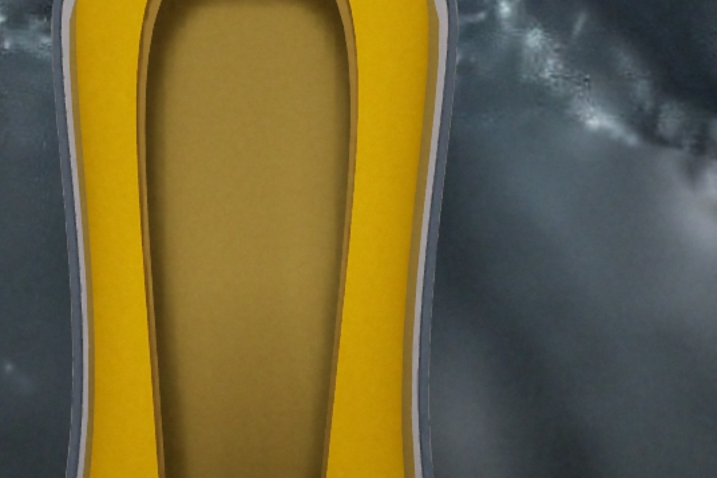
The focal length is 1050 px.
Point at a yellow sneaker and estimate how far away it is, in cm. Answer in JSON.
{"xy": [198, 139], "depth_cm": 17.2}
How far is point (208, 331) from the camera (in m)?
0.165
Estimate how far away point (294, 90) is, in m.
0.174
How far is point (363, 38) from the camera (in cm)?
15.2
